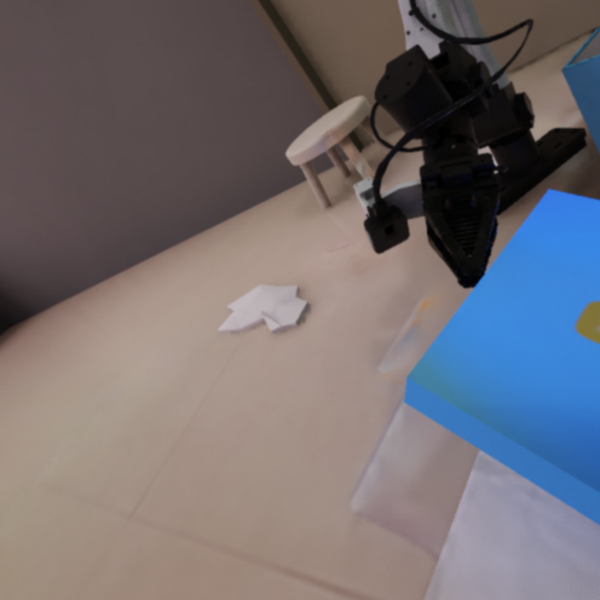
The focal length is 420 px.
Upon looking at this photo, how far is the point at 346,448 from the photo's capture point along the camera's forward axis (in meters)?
0.51

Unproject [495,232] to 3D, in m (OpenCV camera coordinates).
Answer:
(0.189, -0.066, 0.391)

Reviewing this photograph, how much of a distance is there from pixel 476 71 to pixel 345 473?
47.0 centimetres

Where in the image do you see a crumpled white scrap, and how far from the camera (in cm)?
(259, 310), 89.0 cm

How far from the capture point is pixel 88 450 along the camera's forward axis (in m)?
0.98

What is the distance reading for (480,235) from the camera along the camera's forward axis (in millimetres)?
357

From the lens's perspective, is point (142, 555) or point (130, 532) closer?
point (142, 555)

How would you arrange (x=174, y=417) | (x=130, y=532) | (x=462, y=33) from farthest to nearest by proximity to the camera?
1. (x=174, y=417)
2. (x=130, y=532)
3. (x=462, y=33)

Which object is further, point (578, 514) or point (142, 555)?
point (142, 555)

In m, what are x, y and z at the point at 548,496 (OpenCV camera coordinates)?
(0.199, 0.156, 0.339)

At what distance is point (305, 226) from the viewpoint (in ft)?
3.82

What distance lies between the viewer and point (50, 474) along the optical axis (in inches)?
40.08

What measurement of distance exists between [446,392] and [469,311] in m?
0.07

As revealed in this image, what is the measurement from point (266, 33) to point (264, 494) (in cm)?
121.9

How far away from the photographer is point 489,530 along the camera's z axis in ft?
1.15

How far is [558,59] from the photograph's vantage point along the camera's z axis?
91.5 cm

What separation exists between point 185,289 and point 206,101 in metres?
0.68

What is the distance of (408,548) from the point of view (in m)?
0.39
